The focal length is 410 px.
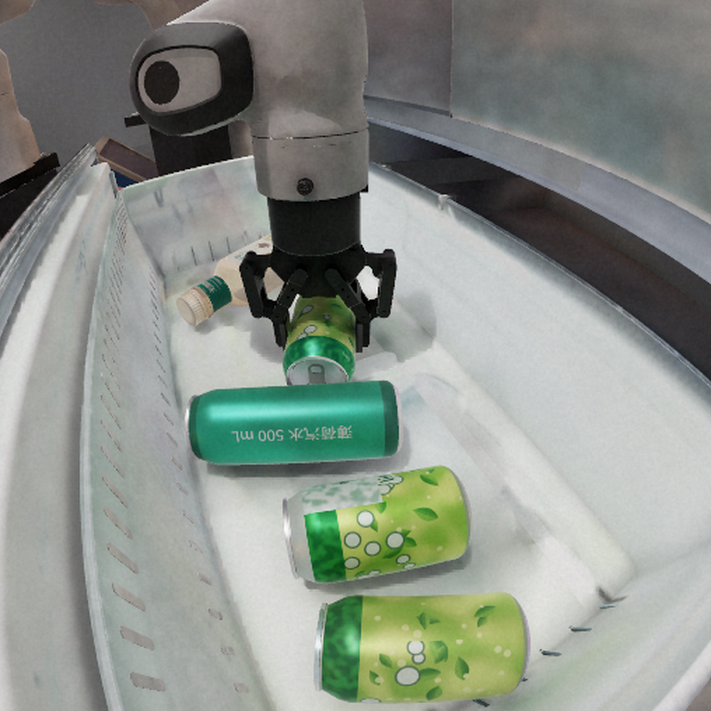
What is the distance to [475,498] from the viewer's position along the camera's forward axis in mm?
300

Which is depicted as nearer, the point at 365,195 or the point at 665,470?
the point at 665,470

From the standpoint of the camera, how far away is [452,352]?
419 mm

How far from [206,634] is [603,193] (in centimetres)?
38.4

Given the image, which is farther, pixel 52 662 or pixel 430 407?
pixel 430 407

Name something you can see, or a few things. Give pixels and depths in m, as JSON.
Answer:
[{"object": "teal green drink can", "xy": [244, 435], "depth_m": 0.287}]

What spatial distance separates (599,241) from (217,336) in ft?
2.66

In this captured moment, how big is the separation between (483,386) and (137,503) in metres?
0.31

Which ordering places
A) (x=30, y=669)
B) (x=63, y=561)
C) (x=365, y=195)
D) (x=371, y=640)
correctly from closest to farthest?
(x=30, y=669) < (x=63, y=561) < (x=371, y=640) < (x=365, y=195)

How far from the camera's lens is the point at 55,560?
0.345 feet

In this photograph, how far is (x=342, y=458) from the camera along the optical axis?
305 mm

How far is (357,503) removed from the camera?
230 millimetres

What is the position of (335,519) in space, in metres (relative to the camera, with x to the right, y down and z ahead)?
(-0.011, 0.094, 0.222)

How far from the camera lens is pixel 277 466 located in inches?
12.83

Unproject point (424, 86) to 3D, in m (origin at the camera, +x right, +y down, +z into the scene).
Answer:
(0.062, -0.235, 0.301)

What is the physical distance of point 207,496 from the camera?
0.991ft

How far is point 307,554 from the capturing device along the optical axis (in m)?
0.21

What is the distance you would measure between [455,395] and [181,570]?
0.917ft
